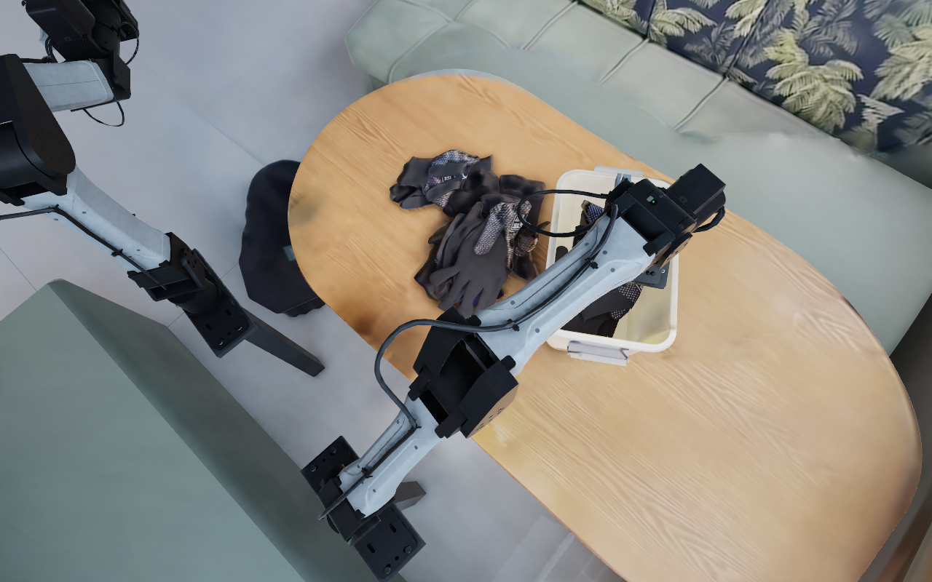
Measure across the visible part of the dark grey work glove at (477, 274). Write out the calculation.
Actual size: about 9.5 cm
Edges: (458, 256), (497, 294)
Apparent size = sqrt((497 - 458)^2 + (294 - 256)^2) = 54 px
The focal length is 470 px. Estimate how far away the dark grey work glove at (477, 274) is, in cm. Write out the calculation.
Depth = focal length * actual size / apparent size = 470 * 9.5 / 54 = 82.7 cm
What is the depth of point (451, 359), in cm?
46.9
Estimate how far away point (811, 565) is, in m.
0.671
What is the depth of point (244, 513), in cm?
88.4
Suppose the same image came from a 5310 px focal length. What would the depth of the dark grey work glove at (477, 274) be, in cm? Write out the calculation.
Depth = focal length * actual size / apparent size = 5310 * 9.5 / 54 = 934.2 cm
